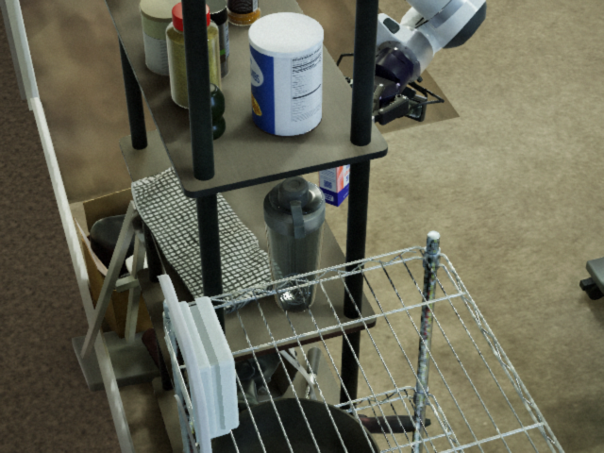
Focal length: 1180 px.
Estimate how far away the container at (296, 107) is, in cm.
166.9
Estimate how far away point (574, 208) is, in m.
3.177
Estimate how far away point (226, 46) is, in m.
1.740
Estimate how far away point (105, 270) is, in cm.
272.2
